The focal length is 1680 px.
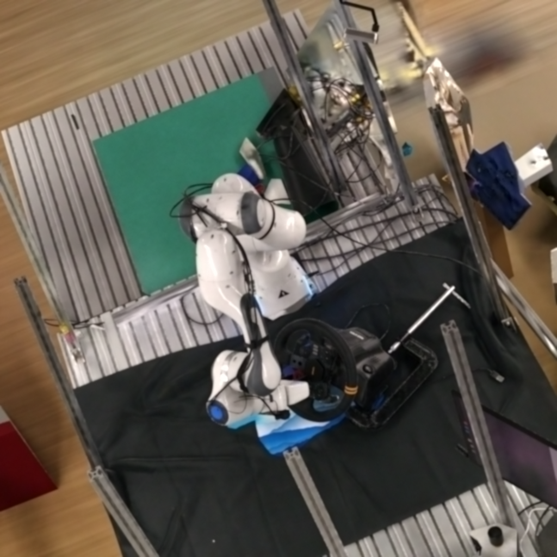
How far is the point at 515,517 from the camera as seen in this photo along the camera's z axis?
418.9cm

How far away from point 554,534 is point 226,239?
1085 millimetres

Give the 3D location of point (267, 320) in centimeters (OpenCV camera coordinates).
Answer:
(-3.1, 11.8, 469.9)

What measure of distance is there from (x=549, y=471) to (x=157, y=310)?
1.433m

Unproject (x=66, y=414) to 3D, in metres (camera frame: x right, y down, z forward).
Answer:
(-0.709, 0.454, 5.601)

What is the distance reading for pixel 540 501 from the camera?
418.6 centimetres

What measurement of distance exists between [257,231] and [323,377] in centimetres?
48.4

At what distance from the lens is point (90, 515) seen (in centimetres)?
534.7

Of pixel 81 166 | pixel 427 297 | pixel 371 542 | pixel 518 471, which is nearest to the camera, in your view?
pixel 518 471

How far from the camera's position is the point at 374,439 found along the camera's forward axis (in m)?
4.414

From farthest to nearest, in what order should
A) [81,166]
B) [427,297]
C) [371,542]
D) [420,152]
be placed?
[420,152] > [81,166] > [427,297] > [371,542]

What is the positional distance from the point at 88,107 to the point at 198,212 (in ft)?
4.656

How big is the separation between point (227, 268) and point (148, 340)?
78.9 cm

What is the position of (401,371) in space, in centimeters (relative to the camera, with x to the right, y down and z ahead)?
(32.9, 24.9, 450.4)

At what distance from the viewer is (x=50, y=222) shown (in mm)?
5147

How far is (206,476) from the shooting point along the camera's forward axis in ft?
14.670

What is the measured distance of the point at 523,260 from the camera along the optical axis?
5522mm

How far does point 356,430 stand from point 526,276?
4.165 ft

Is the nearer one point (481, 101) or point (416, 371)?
point (416, 371)

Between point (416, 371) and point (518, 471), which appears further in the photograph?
point (416, 371)

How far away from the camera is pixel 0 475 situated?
5291 mm

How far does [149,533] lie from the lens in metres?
4.410
